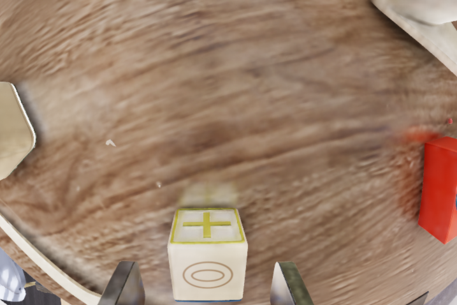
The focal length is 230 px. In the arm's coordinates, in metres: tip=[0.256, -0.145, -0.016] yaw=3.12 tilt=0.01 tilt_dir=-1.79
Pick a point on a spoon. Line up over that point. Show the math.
Spoon: pixel (89, 296)
Going straight down, the gripper lands at: (208, 237)
Error right in the picture ≈ -0.074 m
Error up in the picture ≈ -0.042 m
Picture right, in the arm's axes = (cos(yaw), sin(yaw)) = (cos(3.12), sin(3.12)) = (-1.000, 0.022)
Picture up, in the arm's axes = (-sin(yaw), cos(yaw)) = (-0.022, -1.000)
Move = error right · picture right + error up · picture up = -0.074 · (-1.000, 0.022) + (-0.042) · (-0.022, -1.000) = (0.075, 0.040) m
New position = tip + move = (0.256, -0.145) + (0.075, 0.040) = (0.331, -0.105) m
Length of the move = √(0.075² + 0.040²) = 0.085 m
Lined up already (within 0.02 m)? 0.085 ≥ 0.02, so no
